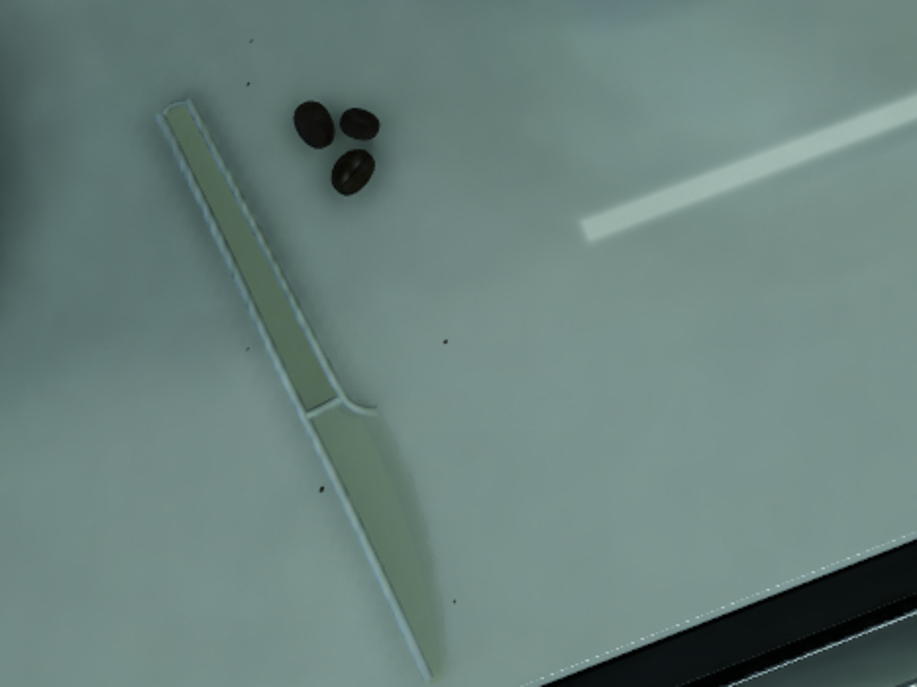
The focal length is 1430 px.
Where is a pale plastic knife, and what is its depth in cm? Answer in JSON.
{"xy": [334, 417], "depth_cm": 33.7}
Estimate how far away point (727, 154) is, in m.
0.346
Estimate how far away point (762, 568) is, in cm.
33.0
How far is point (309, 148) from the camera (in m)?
0.349
